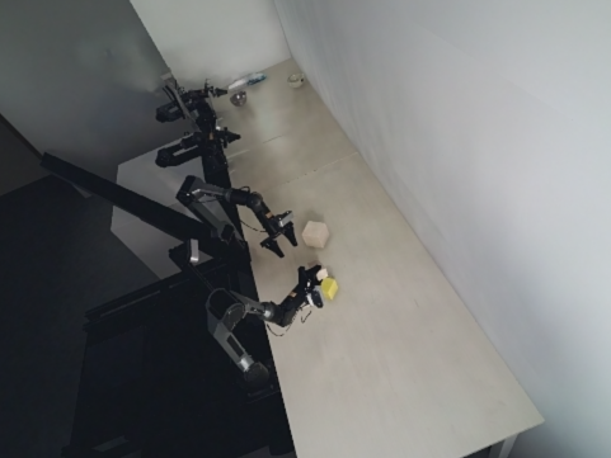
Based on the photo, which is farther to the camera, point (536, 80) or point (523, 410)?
point (523, 410)

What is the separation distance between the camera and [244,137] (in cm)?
243.5

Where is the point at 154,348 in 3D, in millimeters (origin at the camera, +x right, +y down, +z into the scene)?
(-624, 491, 1601)

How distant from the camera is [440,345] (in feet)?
4.148

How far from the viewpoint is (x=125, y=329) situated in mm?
1713

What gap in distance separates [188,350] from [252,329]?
58.8 centimetres

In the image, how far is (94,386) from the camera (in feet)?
4.860

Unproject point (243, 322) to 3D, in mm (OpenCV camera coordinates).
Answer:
(-252, 378, 1563)

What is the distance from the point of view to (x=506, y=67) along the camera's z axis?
1.967 feet

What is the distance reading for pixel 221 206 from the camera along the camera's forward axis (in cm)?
240.1

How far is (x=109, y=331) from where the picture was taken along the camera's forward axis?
1.729 meters

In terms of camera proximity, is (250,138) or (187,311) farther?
(250,138)

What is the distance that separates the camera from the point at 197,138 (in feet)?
6.921

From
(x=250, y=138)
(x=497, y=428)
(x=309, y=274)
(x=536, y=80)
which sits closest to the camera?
(x=536, y=80)

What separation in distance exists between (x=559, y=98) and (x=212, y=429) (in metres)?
1.843

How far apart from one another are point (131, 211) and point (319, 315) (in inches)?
57.30

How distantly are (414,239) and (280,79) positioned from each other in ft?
5.901
